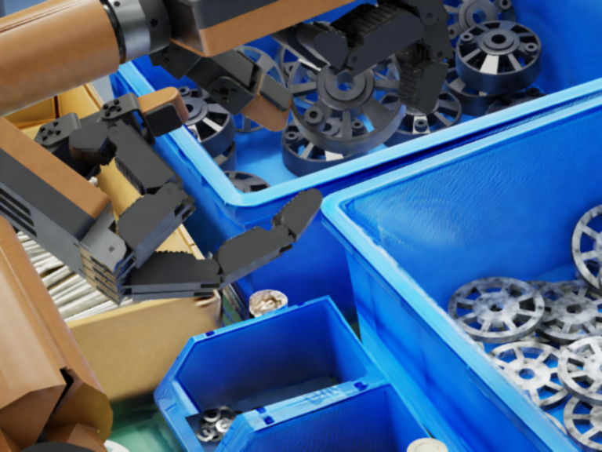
How far does the surface at (356, 64) lie from the point of view of this shot?
(A) 1.38 metres
(B) 0.91 metres
Answer:
(A) 1.38 metres
From where the camera is, is the surface at (255, 342) the more distant one compared to the surface at (5, 278)?
(A) No
(B) Yes
Answer:
(B) Yes
What's the z-distance of the surface at (254, 362) from the camera?
(A) 1.81 metres
(B) 3.96 metres
(C) 8.65 metres
(D) 18.92 metres
Answer:
(A) 1.81 metres
Guess how far the surface at (568, 220) is from the lens.
(A) 1.91 metres
(B) 0.99 metres
Answer:
(A) 1.91 metres
Estimate the camera's range to the surface at (524, 48).
(A) 2.07 metres
(B) 0.96 metres
Answer:
(A) 2.07 metres
Is the surface at (159, 141) more than 1.5 metres from where the picture was taken?
(A) No
(B) Yes
Answer:
(B) Yes
In three-dimensional space, how far apart are the surface at (356, 64) and the surface at (159, 141)?
(A) 0.56 metres
(B) 0.84 metres
Answer:
(A) 0.56 metres
